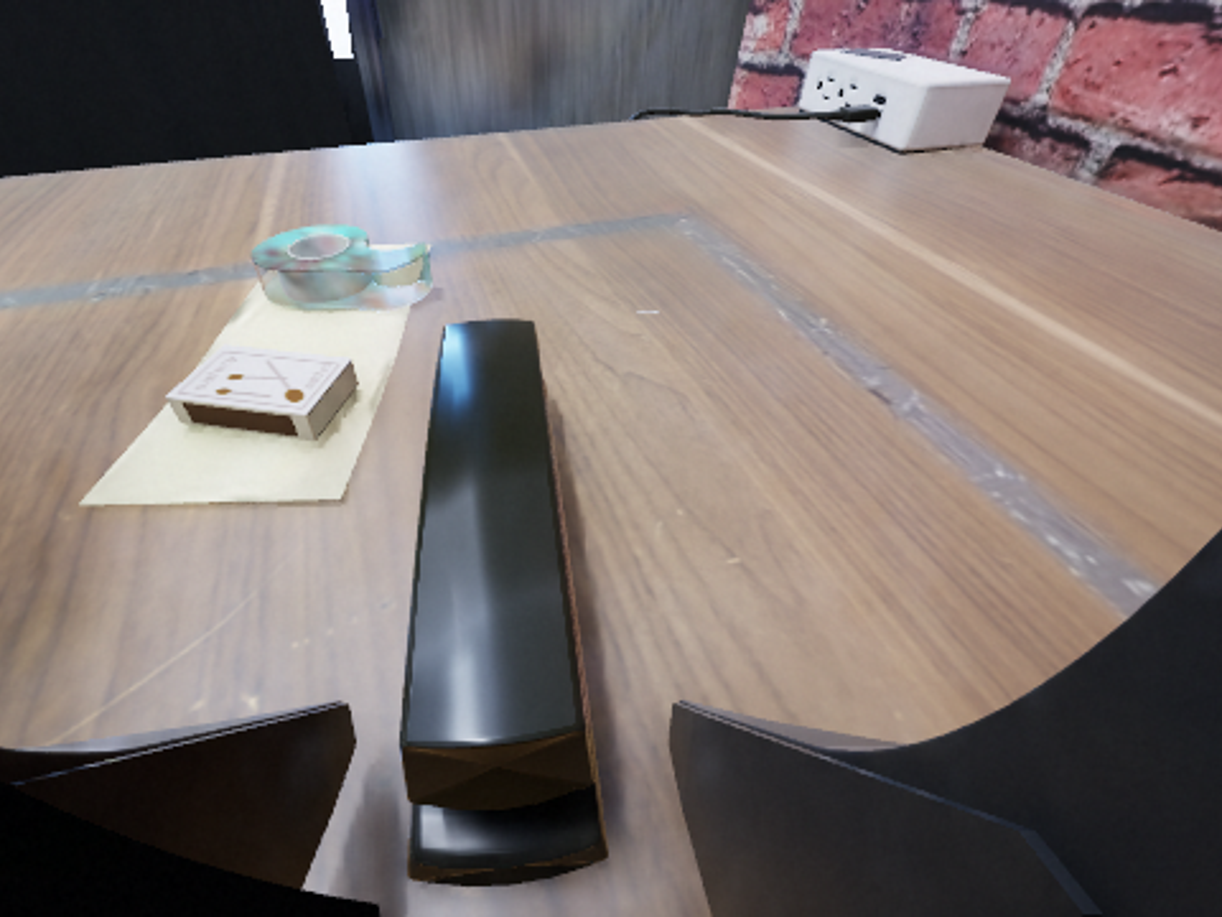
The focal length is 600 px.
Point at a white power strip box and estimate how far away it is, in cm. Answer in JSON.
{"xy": [935, 108], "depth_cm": 42.0}
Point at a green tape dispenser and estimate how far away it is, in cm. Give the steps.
Pixel: (332, 281)
Endpoints: (254, 267), (430, 267)
Apparent span = 430 − 254 = 176 px
Real span ≈ 7.8 cm
Depth = focal length × real span ÷ apparent span = 600 × 7.8 ÷ 176 = 26.6 cm
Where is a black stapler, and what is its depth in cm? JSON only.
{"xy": [490, 767], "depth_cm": 9.5}
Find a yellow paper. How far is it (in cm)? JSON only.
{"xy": [329, 464], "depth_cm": 20.2}
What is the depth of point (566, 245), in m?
0.332
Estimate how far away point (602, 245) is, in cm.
33.2
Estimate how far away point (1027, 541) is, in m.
0.174
